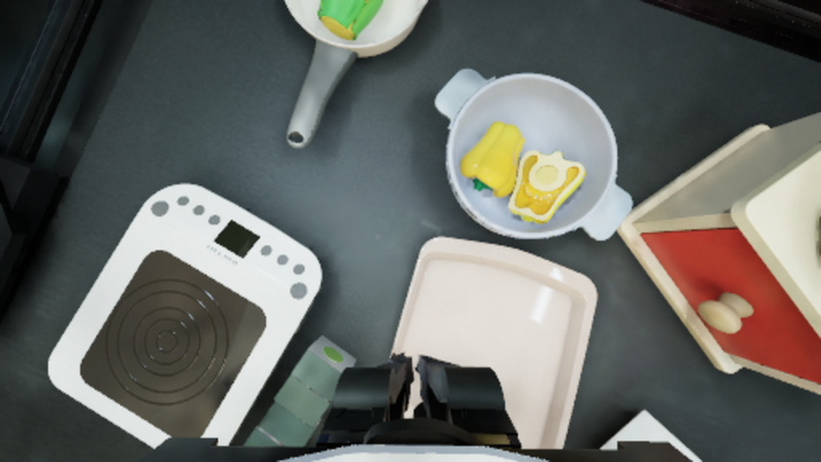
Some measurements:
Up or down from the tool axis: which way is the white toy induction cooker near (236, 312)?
up
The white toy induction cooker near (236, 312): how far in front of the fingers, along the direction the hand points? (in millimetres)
48
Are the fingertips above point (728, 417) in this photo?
yes
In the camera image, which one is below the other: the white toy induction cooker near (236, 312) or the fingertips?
the fingertips
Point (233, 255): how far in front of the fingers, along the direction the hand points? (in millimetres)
48
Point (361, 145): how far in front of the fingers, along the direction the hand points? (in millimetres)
81
